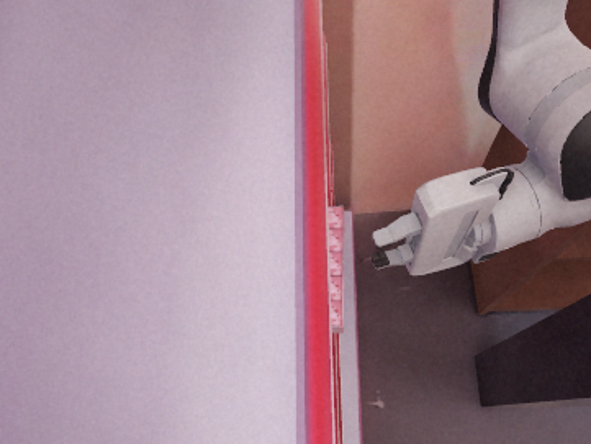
Is distance camera to point (413, 215) smaller than 76 cm?
Answer:
Yes
I need to know if point (554, 79) is closer than 82 cm to the camera.
Answer:
Yes
What's the spatial distance between point (513, 54) and point (413, 215), in centimetres? Reply in plain English.
Answer:
Point (513, 54) and point (413, 215) are 18.7 cm apart.
